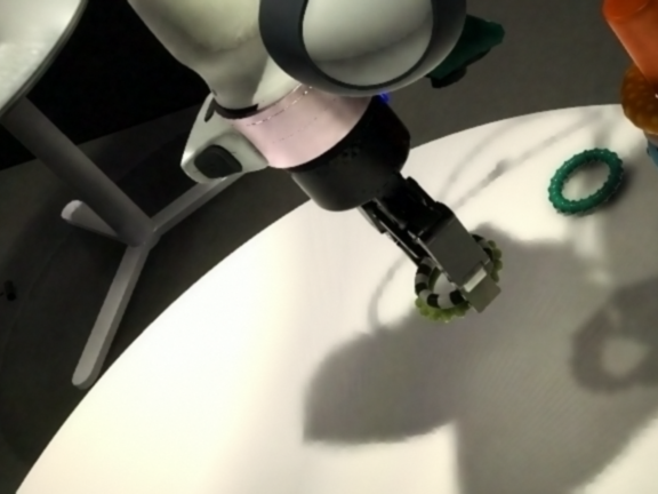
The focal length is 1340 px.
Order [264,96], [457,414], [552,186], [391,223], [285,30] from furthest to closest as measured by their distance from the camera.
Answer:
[552,186], [457,414], [391,223], [264,96], [285,30]

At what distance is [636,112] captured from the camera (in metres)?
0.880

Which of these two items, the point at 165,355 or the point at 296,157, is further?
the point at 165,355

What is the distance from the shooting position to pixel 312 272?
3.903 feet

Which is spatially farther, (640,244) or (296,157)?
(640,244)

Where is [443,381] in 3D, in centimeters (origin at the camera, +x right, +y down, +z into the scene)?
(8.6, 10.1, 100.5)

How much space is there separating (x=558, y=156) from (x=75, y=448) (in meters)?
0.513

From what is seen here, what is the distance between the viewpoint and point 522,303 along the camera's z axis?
3.310 ft

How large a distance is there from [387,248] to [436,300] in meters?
0.260

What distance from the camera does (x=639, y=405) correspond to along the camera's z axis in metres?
0.884

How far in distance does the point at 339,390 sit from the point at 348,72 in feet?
1.533

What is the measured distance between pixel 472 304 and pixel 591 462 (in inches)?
5.08

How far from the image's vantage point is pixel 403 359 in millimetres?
1047

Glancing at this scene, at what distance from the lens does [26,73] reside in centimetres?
271.2

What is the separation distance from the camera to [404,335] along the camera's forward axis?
1064mm

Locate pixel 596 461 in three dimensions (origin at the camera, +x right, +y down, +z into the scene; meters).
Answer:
(0.175, 0.140, 0.875)

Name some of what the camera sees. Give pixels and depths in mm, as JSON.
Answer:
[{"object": "light green ring", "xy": [459, 312], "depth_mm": 885}, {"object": "dark green ring", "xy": [558, 201], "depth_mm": 1040}]

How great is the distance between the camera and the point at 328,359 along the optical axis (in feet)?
3.610
